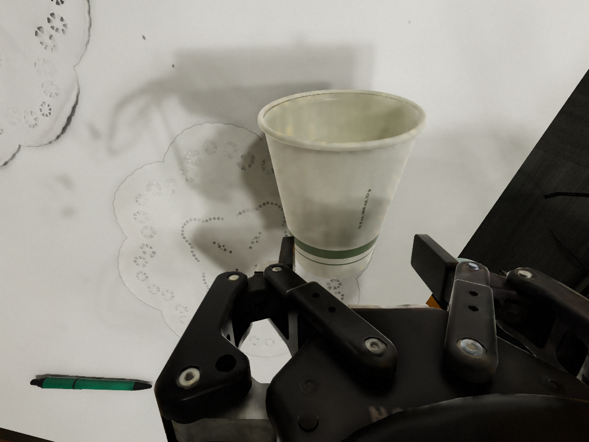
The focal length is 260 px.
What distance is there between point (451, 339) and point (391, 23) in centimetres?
21.0

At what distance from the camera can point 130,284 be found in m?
0.268

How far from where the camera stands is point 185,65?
20.0cm

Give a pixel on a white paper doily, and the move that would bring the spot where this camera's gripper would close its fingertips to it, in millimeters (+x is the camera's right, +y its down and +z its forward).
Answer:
[214, 172], offset (-106, -57, 56)

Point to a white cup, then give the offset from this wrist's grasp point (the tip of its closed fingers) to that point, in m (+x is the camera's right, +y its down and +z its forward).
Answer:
(325,204), offset (-0.020, -0.024, -0.032)

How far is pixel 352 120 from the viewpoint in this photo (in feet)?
0.602

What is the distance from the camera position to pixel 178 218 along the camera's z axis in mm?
242

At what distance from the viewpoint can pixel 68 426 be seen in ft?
1.155

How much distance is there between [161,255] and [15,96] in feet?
0.557

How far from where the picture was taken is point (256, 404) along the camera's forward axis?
0.229 feet

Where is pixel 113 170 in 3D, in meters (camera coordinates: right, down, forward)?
(-0.159, -0.044, 0.230)

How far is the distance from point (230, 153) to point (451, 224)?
0.207m

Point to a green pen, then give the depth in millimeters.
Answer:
[100, 385], 310 millimeters

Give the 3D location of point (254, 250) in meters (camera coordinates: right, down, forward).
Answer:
(-0.038, 0.028, 0.251)

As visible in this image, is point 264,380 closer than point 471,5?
No

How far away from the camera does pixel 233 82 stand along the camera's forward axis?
20.3cm

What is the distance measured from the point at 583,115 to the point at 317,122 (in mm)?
1176

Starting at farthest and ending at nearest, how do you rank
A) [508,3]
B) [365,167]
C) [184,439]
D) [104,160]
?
1. [104,160]
2. [508,3]
3. [365,167]
4. [184,439]

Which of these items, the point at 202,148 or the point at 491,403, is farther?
the point at 202,148

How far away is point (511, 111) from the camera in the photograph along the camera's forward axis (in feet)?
0.674
